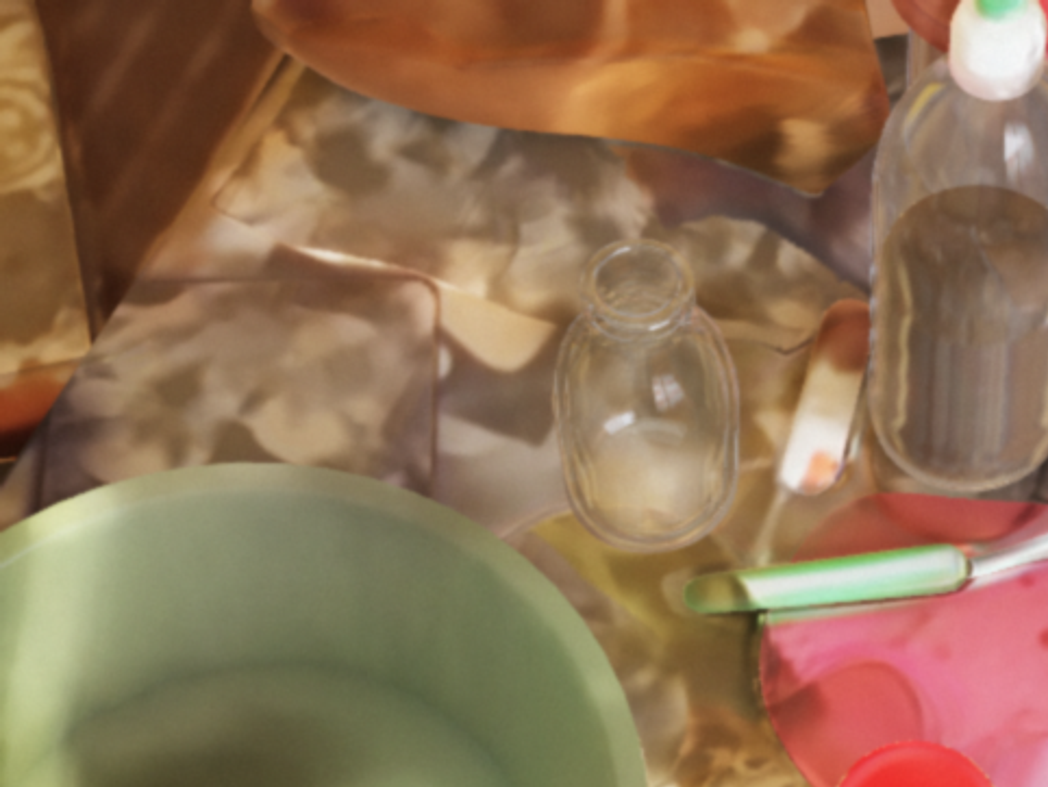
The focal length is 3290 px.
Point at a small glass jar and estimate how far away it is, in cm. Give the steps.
Pixel: (659, 455)
Edge pixels: (552, 395), (738, 395)
Size in the image = 738 - 552 = 186 px
Physical size ~ 6.9 cm
Depth = focal length * physical size / size in the image = 3290 * 6.9 / 186 = 122.0 cm
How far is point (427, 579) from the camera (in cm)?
118.3
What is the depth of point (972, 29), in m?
1.067
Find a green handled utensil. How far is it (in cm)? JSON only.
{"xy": [816, 585], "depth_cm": 124.4}
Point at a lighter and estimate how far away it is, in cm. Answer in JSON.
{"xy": [829, 433], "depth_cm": 127.7}
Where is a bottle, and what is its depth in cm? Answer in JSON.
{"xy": [953, 257], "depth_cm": 113.1}
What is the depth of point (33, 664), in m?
1.190
